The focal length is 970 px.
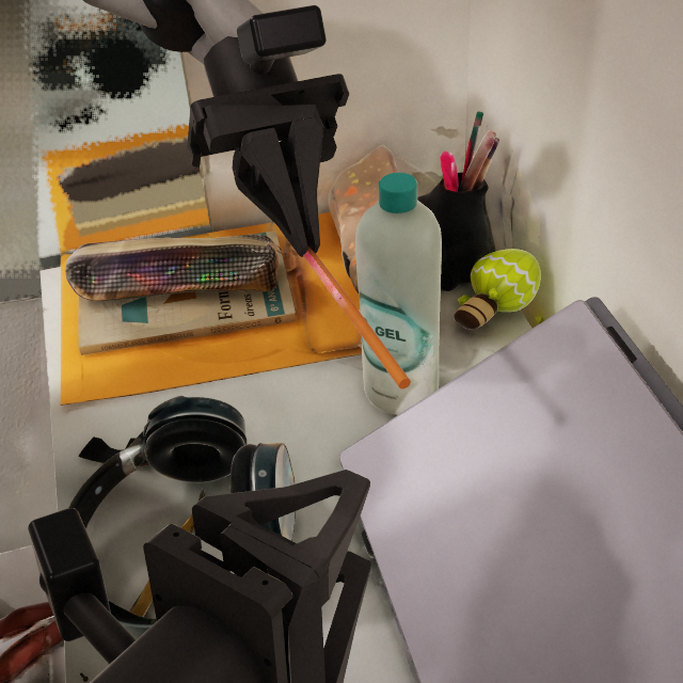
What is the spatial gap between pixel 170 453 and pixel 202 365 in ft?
0.516

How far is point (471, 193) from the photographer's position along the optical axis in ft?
3.002

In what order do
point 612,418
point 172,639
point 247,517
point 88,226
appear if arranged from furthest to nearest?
point 88,226 → point 612,418 → point 247,517 → point 172,639

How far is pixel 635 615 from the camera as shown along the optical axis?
1.900 feet

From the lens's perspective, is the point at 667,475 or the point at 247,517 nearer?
the point at 247,517

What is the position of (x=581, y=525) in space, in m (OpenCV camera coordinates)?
(0.156, 0.120, 0.632)

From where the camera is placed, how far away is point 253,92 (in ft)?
1.997

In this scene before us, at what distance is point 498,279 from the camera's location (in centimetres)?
89.5

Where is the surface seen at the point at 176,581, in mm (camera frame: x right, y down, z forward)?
(-64, 93, 379)

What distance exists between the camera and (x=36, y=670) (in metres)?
1.153

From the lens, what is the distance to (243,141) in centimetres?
60.1

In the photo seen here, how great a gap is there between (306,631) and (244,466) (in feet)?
1.049

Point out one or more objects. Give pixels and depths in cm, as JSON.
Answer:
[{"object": "beige book", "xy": [223, 312], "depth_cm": 92.6}, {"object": "headphones", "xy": [201, 445], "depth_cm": 75.9}, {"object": "lime green ornament", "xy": [519, 273], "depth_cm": 89.2}, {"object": "orange pencil", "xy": [360, 322], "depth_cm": 56.4}, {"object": "holographic pencil case", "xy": [100, 279], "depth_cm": 93.8}]

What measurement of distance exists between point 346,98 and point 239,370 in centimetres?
32.6

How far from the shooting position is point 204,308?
3.051 feet

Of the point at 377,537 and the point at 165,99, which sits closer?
the point at 377,537

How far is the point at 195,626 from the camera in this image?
14.61 inches

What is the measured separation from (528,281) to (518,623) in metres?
0.368
